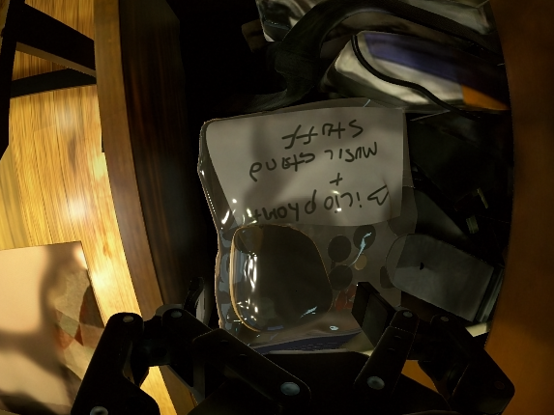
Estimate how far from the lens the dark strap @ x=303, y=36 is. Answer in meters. 0.141
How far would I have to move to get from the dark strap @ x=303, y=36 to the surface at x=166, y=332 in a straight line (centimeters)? 15.6
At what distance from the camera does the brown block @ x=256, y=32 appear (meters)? 0.217
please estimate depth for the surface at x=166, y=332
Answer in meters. 0.100
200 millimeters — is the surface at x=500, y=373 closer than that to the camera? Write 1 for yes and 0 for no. 1
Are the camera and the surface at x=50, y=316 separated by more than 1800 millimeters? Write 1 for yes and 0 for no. 0
